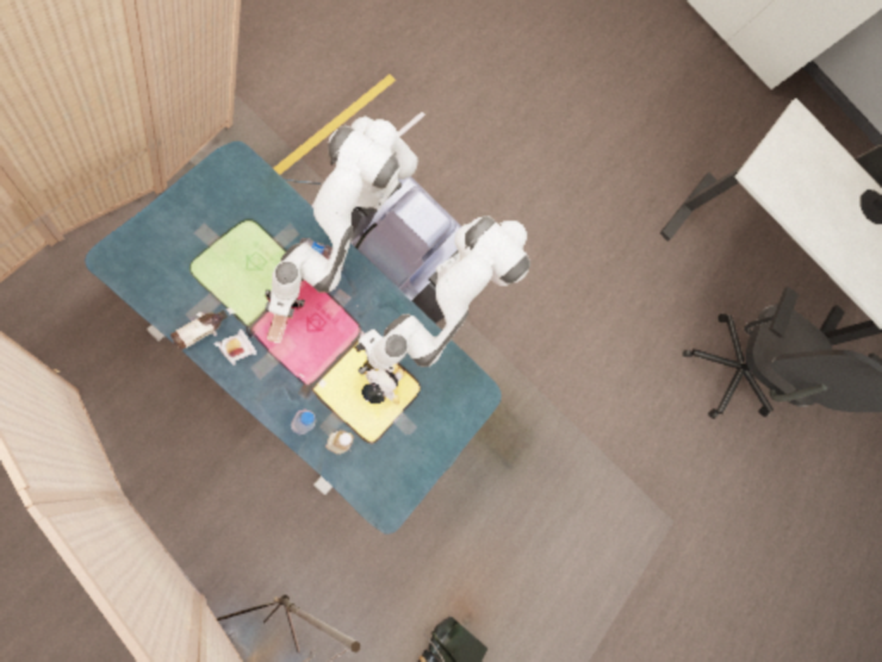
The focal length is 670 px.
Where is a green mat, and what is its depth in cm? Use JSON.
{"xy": [247, 249], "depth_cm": 236.4}
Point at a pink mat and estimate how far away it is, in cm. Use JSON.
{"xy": [297, 350], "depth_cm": 233.4}
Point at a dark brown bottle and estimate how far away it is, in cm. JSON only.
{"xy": [205, 326], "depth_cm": 219.9}
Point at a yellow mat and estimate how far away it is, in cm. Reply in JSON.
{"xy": [335, 393], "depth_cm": 234.2}
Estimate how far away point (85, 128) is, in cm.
228.7
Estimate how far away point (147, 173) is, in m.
2.862
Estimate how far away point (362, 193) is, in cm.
245.8
